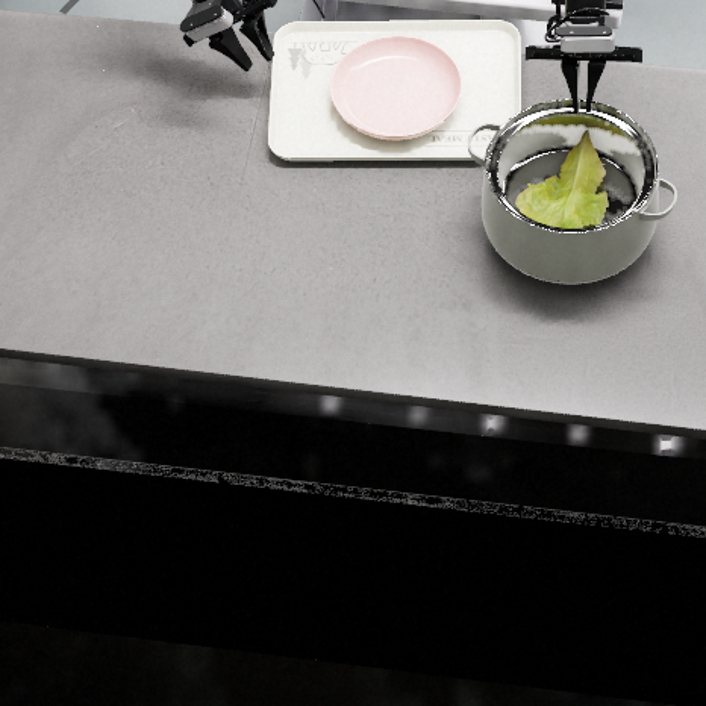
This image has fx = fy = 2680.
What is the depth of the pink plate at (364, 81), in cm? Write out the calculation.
Real size: about 19.7 cm
Opposite edges: (330, 87), (461, 87)
Apparent size = 461 - 330 = 131 px
Distance = focal length * real size / apparent size = 2680 * 19.7 / 131 = 403.0 cm
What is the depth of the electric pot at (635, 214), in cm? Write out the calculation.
Real size: about 26.1 cm
Opposite edges: (483, 224), (657, 158)
Apparent size = sqrt((657 - 483)^2 + (224 - 158)^2) = 186 px
Distance = focal length * real size / apparent size = 2680 * 26.1 / 186 = 376.1 cm
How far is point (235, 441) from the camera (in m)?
3.74
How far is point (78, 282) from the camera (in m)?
3.90
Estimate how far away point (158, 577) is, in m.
4.31
